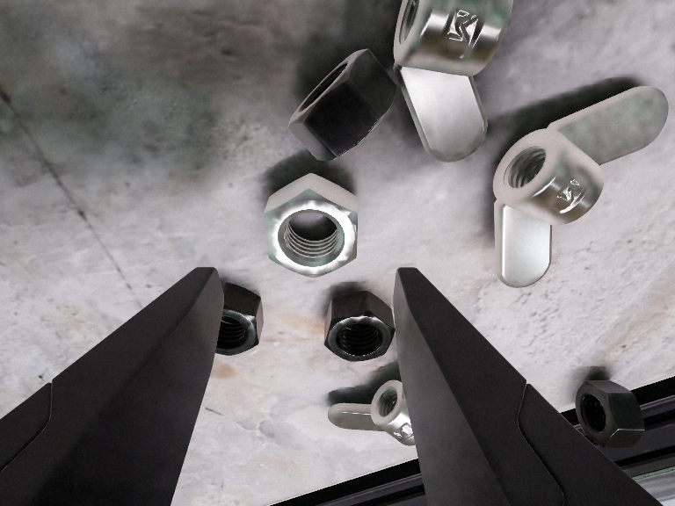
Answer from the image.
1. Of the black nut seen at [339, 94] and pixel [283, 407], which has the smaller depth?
the black nut seen at [339, 94]
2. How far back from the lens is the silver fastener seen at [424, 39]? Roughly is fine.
0.07 metres
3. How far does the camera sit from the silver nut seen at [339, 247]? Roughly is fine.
0.10 metres
